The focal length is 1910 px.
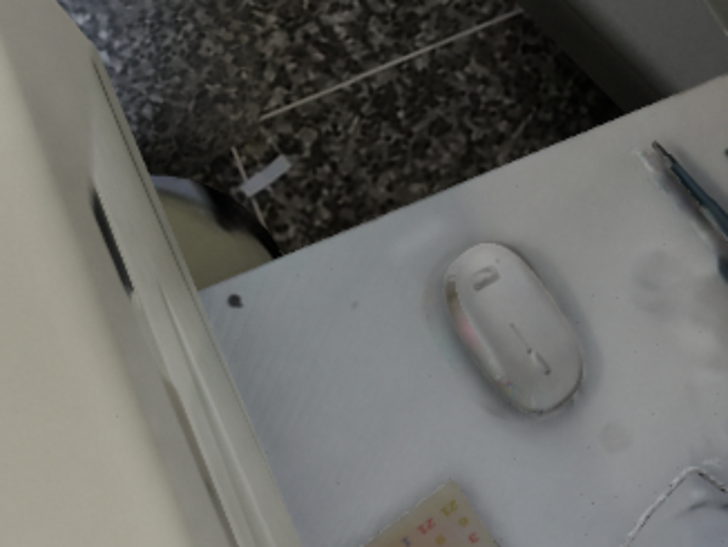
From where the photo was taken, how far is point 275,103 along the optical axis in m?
2.11

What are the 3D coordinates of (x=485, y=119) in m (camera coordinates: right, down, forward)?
(0.132, -0.167, 2.078)

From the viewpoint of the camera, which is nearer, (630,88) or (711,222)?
(711,222)

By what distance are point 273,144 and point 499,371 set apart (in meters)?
1.03

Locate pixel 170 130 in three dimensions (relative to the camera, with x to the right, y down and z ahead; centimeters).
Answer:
(-21.5, -15.9, 211.7)

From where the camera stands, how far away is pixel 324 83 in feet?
6.91

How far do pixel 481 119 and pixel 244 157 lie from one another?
263 millimetres

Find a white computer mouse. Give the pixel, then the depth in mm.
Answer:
(548, 360), 1100 mm

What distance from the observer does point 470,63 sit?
6.861ft

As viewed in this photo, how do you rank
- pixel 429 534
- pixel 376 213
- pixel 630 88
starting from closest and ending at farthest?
pixel 429 534
pixel 630 88
pixel 376 213

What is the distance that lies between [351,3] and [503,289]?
1064mm

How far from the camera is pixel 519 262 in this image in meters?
1.12

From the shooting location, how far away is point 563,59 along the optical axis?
2080 millimetres

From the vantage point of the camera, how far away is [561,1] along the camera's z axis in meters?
1.85

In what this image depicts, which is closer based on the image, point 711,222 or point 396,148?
point 711,222

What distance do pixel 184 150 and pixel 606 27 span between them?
526mm

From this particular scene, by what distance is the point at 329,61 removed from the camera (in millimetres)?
2110

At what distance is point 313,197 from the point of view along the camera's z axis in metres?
2.08
